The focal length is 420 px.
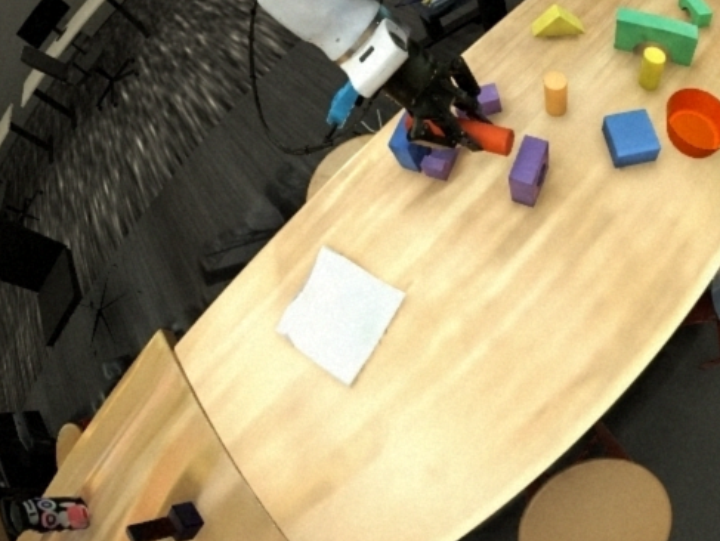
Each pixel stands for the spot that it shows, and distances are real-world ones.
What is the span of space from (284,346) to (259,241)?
147.0 cm

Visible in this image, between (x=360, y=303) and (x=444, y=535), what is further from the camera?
(x=360, y=303)

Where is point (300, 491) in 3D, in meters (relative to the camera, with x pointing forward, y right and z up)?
(0.615, -0.101, -0.362)

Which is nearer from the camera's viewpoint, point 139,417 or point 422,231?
point 422,231

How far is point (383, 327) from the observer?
630mm

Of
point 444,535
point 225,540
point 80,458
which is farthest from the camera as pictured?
point 80,458

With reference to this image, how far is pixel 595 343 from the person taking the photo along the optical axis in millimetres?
500

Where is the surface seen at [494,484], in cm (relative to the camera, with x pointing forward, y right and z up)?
(50.5, 17.9, -29.9)

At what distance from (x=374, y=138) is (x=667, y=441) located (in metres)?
1.43

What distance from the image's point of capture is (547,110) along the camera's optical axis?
23.68 inches

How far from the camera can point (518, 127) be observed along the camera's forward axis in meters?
0.63

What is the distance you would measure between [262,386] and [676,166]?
0.77 m

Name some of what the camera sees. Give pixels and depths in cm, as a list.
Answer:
- purple arch [441, 170]: 62.3 cm
- orange bowl [697, 123]: 49.1 cm
- small green arch [691, 2]: 49.6 cm
- red cylinder [491, 133]: 49.9 cm
- white square sheet [354, 300]: 66.2 cm

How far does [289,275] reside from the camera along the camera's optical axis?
2.399 feet

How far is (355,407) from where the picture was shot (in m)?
0.62

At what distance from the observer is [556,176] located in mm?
581

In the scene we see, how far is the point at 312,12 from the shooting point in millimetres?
368

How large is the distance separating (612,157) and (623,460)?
0.60 meters
